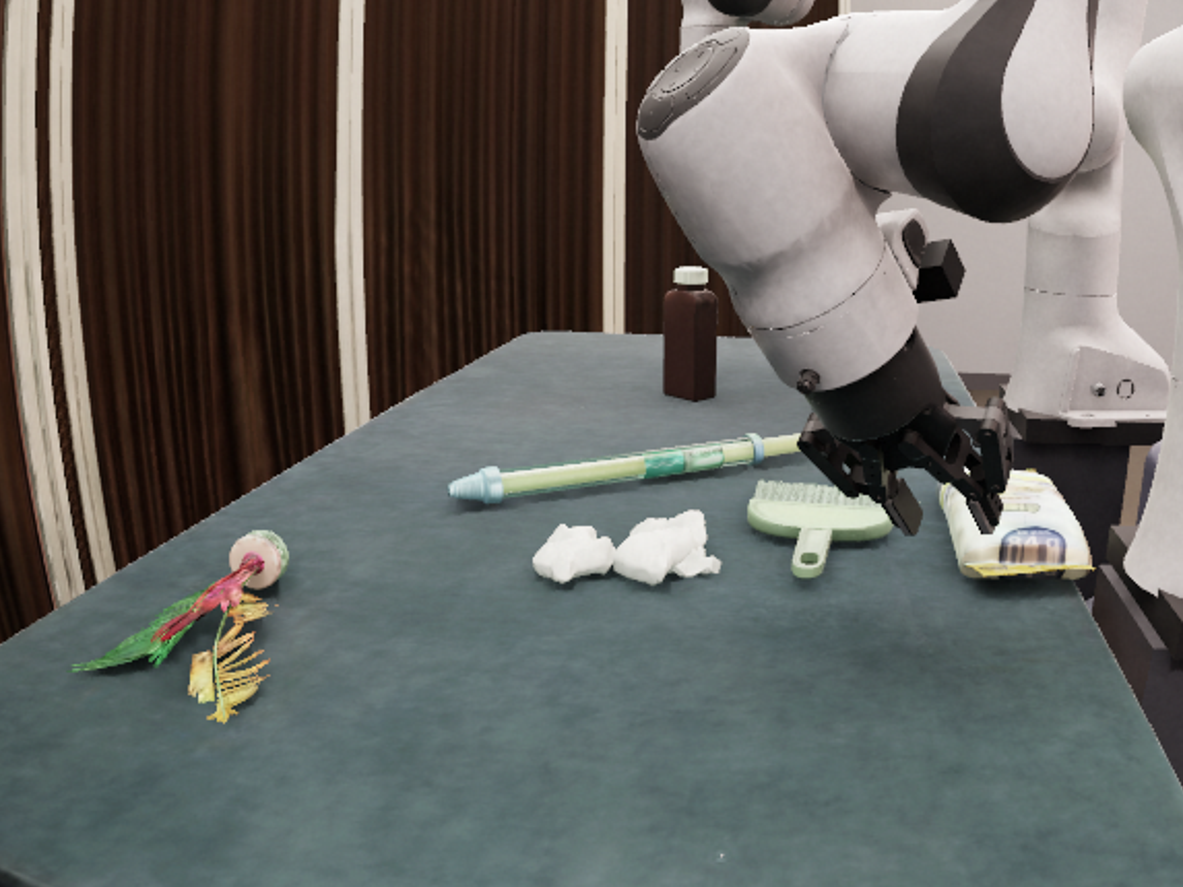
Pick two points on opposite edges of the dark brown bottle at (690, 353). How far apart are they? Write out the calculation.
True span ≈ 14.0 cm
Edge pixels: (690, 284), (690, 399)
Span in pixels = 399 − 284 = 115 px
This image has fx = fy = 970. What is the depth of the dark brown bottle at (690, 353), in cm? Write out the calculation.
Distance from the camera = focal length × true span / span in pixels = 970 × 14.0 / 115 = 118.1 cm
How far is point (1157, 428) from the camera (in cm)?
101.6
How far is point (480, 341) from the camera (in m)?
1.760
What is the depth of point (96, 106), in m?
1.195
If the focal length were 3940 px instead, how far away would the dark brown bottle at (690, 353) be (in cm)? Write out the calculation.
Distance from the camera = focal length × true span / span in pixels = 3940 × 14.0 / 115 = 479.7 cm
